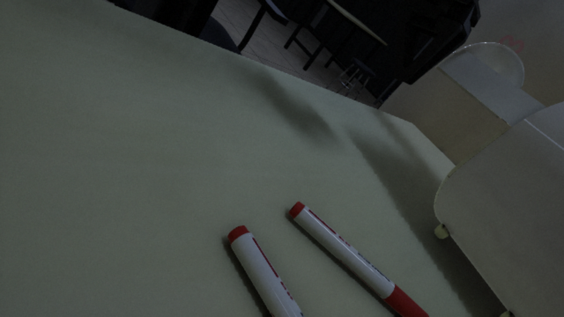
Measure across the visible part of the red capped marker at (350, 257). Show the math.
Real span ≈ 10.2 cm
Edge pixels: (293, 206), (391, 293)
Span in pixels = √((391 − 293)² + (293 − 206)²) = 131 px
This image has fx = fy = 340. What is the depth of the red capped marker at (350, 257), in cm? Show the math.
Depth = focal length × real span ÷ span in pixels = 340 × 10.2 ÷ 131 = 26.5 cm
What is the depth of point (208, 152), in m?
0.28
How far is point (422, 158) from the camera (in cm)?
74.8
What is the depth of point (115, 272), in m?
0.17
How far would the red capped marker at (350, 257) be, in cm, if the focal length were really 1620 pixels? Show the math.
Depth = focal length × real span ÷ span in pixels = 1620 × 10.2 ÷ 131 = 126.1 cm
